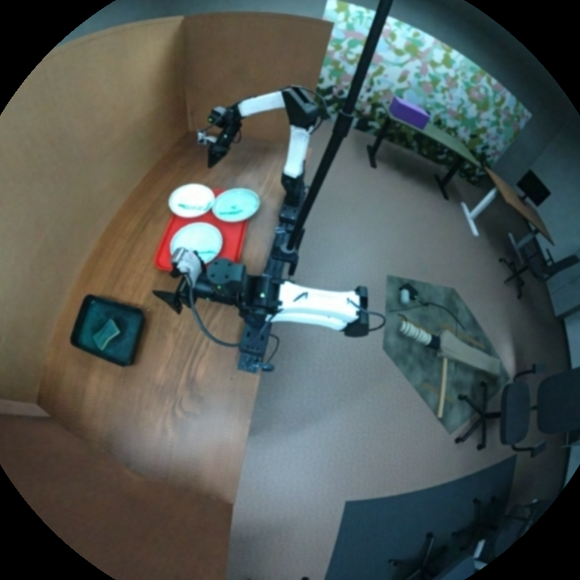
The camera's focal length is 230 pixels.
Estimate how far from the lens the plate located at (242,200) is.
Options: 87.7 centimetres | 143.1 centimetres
87.7 centimetres
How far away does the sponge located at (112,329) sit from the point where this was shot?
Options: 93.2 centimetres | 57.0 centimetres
57.0 centimetres
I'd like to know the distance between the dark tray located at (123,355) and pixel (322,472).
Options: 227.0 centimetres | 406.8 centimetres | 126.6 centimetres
126.6 centimetres
